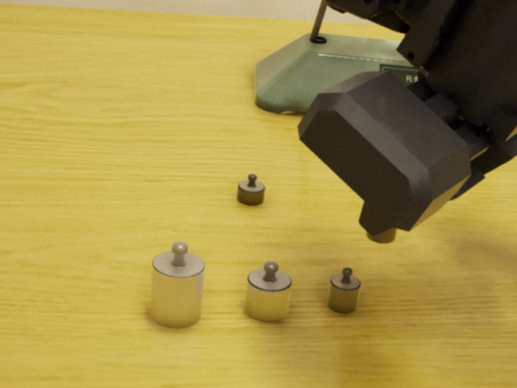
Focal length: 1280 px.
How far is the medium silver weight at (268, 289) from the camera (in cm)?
59.7
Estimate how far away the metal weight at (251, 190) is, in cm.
70.2
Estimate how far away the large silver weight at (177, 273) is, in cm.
58.0
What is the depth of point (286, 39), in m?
0.909
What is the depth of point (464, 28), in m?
0.526
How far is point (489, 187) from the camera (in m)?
0.744
